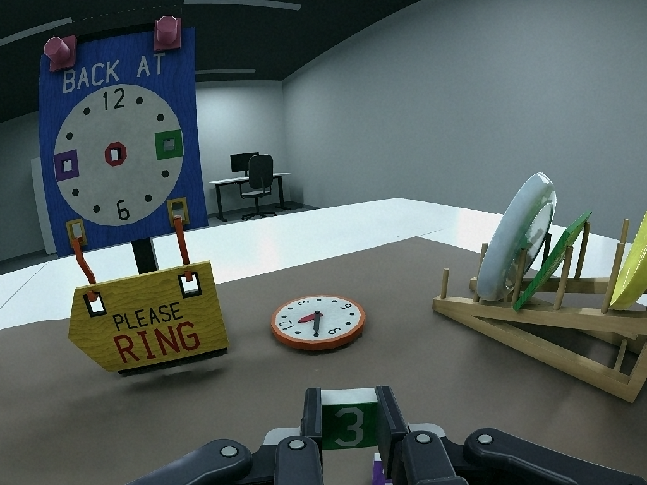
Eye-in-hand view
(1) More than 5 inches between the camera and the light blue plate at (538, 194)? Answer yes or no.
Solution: Yes
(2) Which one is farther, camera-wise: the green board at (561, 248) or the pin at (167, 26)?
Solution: The green board
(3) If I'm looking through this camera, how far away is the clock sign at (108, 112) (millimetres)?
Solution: 201 millimetres
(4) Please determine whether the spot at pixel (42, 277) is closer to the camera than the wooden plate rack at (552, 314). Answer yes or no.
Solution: No
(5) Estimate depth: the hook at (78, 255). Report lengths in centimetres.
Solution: 21.0 centimetres
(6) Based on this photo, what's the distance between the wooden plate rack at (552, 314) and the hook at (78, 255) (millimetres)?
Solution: 481 millimetres
